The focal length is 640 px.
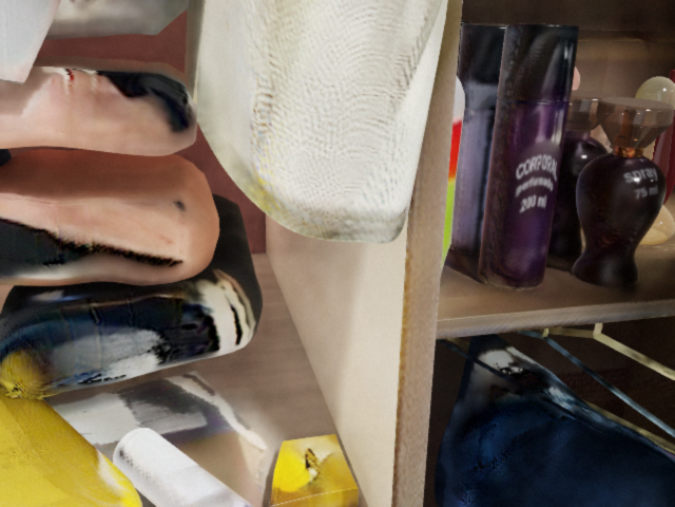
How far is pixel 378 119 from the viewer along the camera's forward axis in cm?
21.1

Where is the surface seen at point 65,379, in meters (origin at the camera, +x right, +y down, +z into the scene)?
(-0.158, 0.073, 0.375)

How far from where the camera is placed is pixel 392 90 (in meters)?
0.209

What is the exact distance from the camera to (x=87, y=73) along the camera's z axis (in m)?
0.367

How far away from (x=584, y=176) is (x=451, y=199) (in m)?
0.109

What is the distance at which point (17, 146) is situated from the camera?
36.2 centimetres

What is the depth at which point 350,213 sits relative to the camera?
22.3 cm

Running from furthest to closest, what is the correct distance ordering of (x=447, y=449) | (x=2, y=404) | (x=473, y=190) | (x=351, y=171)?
(x=447, y=449)
(x=473, y=190)
(x=2, y=404)
(x=351, y=171)

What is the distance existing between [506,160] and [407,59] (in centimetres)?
26.1

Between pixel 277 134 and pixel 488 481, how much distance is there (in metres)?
0.569

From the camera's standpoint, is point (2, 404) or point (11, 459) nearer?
point (11, 459)

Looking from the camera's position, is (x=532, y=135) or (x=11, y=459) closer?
(x=11, y=459)

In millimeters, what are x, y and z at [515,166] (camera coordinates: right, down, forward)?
(124, -60, 448)

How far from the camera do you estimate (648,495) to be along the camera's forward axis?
52.3cm

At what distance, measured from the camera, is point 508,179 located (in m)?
0.453

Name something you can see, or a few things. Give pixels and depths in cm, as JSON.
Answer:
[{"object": "yellow hanger", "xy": [594, 335], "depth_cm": 61.6}, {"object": "purple spray bottle", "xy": [510, 243], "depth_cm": 46.6}, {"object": "dark bottle", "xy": [611, 235], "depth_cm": 47.7}]

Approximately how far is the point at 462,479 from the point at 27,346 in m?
0.494

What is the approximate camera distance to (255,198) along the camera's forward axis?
0.673ft
